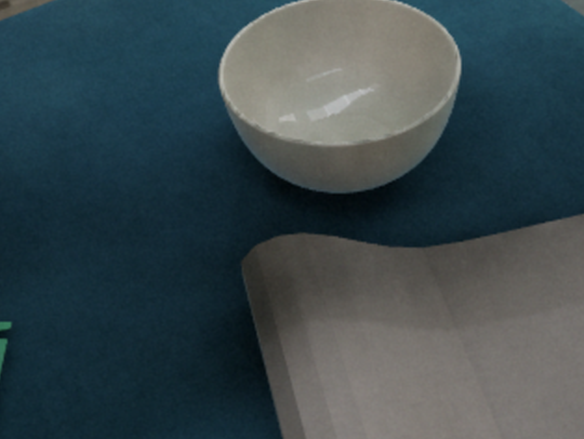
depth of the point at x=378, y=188 21.0 inches.
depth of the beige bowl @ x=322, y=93 22.4 inches.
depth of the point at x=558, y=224 19.6 inches.
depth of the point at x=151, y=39 25.1 inches.
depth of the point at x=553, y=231 19.5 inches.
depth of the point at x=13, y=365 18.8 inches.
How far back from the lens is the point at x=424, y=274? 18.9 inches.
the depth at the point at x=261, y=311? 17.6 inches.
